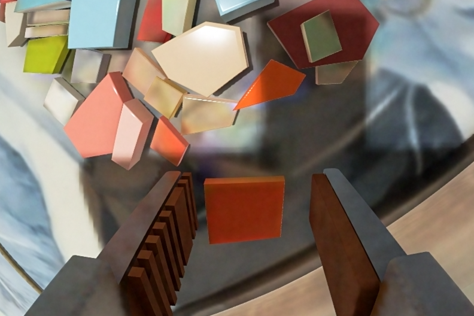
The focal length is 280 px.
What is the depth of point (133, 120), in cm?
6.3
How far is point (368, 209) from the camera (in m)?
0.051
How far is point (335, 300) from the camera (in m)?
0.044
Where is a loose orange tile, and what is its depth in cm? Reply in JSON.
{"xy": [243, 218], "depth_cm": 7.9}
